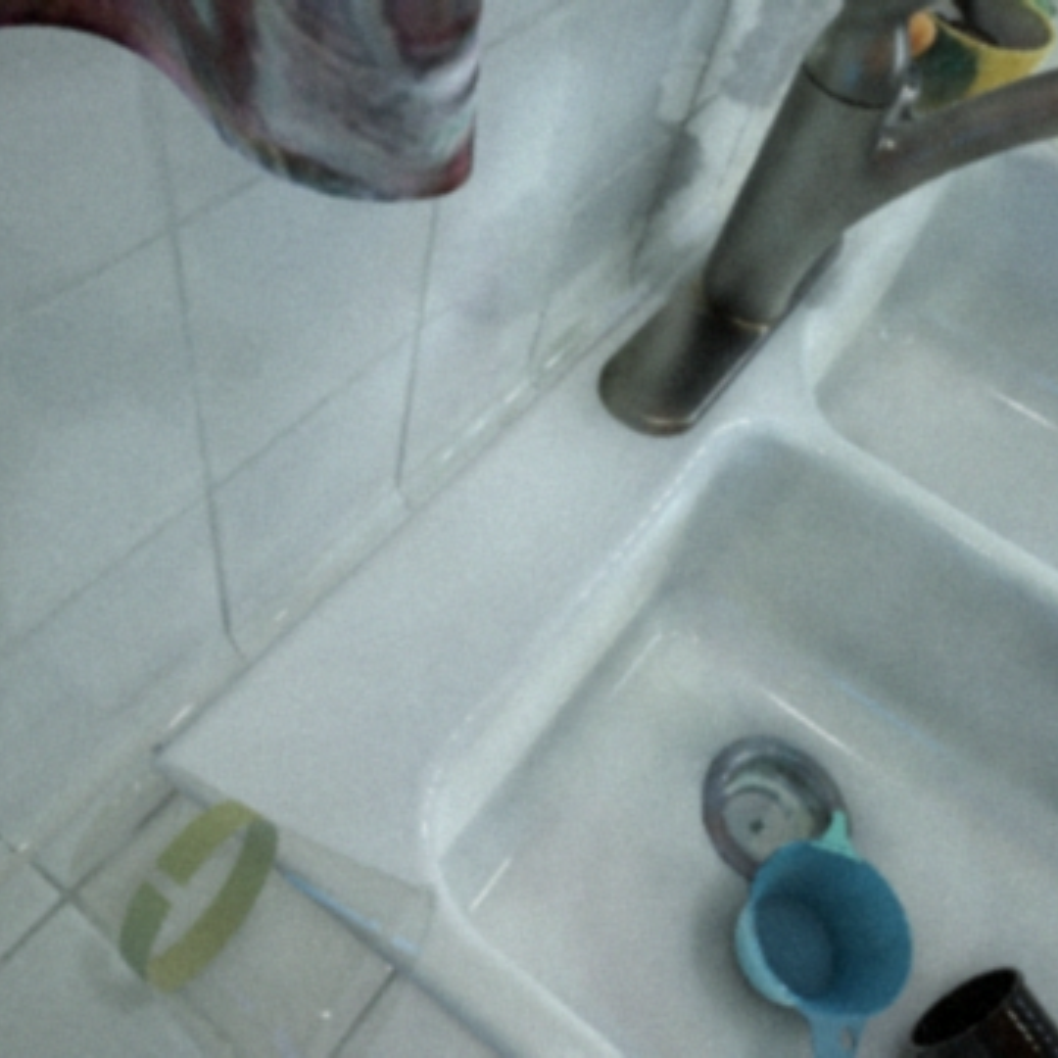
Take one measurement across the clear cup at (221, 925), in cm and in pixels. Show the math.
Real size: about 12.6 cm
Opposite edges: (73, 857), (396, 1007)
Apparent size = sqrt((396 - 73)^2 + (1007 - 857)^2) = 356 px
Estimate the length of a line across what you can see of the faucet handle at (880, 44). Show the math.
Real size: about 4.2 cm
Opposite edges: (829, 23), (910, 57)
Apparent size = sqrt((910 - 829)^2 + (57 - 23)^2) = 88 px
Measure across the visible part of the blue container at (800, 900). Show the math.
Real size: about 9.7 cm
Opposite edges: (758, 989), (898, 899)
Apparent size = sqrt((898 - 758)^2 + (989 - 899)^2) = 166 px
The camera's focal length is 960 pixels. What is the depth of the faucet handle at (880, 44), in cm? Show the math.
Depth = focal length * real size / apparent size = 960 * 4.2 / 88 = 45.8 cm
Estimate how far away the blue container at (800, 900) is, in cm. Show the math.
Depth = focal length * real size / apparent size = 960 * 9.7 / 166 = 56.1 cm
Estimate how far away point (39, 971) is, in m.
0.339
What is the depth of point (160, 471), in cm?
29.2
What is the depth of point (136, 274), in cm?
23.2
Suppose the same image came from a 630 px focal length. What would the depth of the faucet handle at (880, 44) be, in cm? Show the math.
Depth = focal length * real size / apparent size = 630 * 4.2 / 88 = 30.1 cm
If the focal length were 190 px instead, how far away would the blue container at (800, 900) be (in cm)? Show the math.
Depth = focal length * real size / apparent size = 190 * 9.7 / 166 = 11.1 cm
